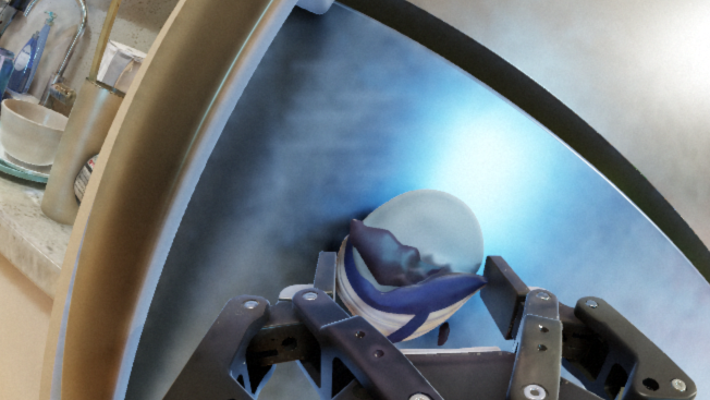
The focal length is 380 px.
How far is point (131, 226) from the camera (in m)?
0.115
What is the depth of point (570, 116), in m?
0.172
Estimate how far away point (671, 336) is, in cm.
18.7
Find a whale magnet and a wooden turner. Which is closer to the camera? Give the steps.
Whale magnet: at (418, 259), depth ~ 16.0 cm
Wooden turner: at (100, 41), depth ~ 36.5 cm
Depths: 16.0 < 36.5
Closer: whale magnet
